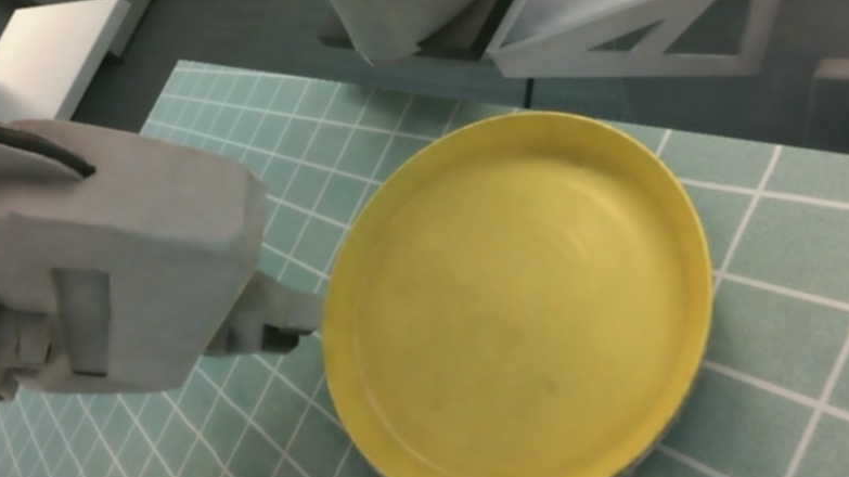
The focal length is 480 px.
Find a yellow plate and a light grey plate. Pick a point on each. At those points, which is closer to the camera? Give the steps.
Yellow plate: at (525, 257), depth ≈ 23.3 cm
Light grey plate: at (654, 442), depth ≈ 16.9 cm
Compare the depths: 16.9 < 23.3
Closer: light grey plate
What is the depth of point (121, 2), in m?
1.075
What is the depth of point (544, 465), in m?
0.200
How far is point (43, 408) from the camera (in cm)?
57.1
